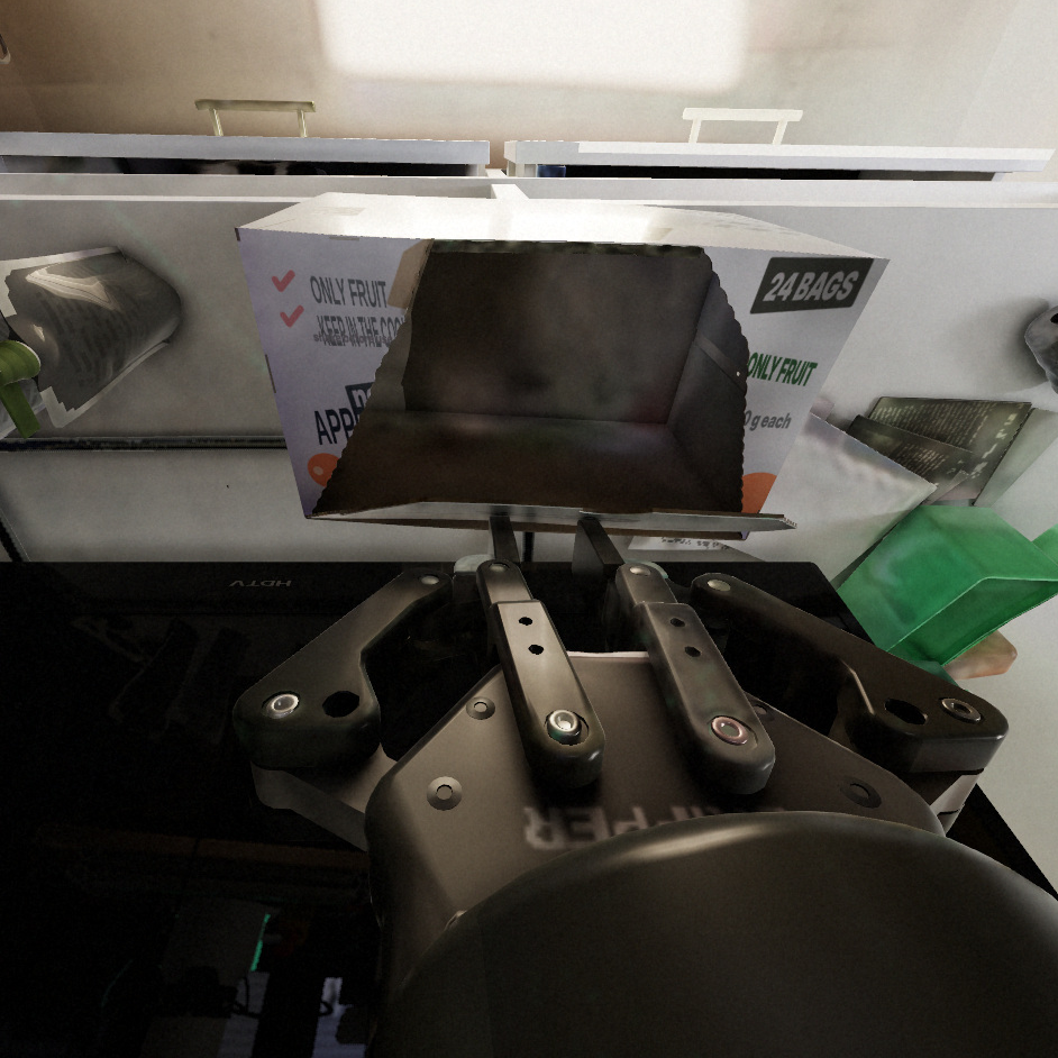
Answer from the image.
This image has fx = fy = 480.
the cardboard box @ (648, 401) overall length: 9.5 inches.
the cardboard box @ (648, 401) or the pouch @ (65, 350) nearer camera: The pouch.
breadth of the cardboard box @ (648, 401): 6.1 inches.
